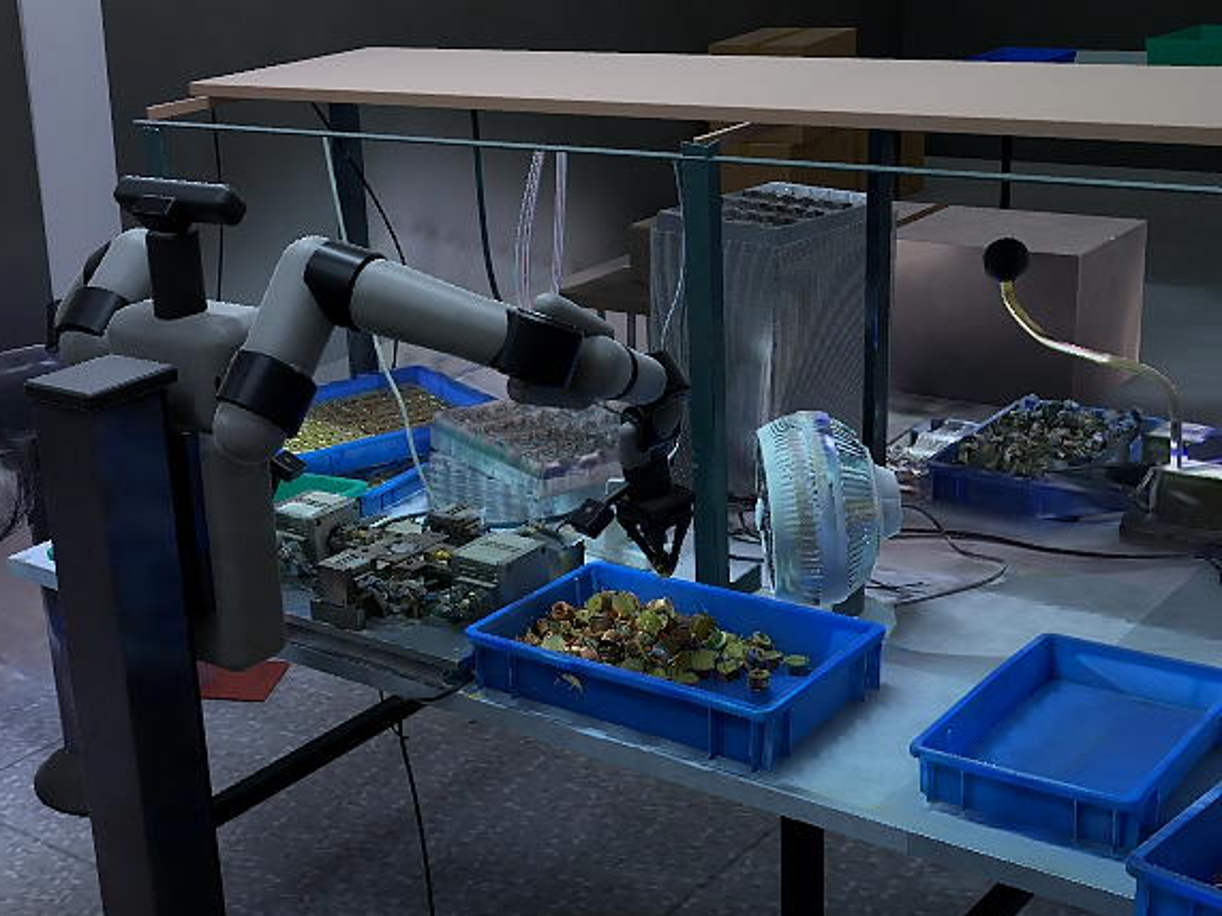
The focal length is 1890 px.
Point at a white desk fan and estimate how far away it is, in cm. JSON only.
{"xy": [812, 531], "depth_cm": 232.8}
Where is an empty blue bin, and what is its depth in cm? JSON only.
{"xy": [1051, 762], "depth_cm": 209.1}
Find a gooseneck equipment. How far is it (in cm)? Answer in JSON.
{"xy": [1169, 501], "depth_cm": 266.4}
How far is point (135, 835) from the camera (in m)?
2.15
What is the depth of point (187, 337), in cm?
205.2
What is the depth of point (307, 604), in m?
2.58
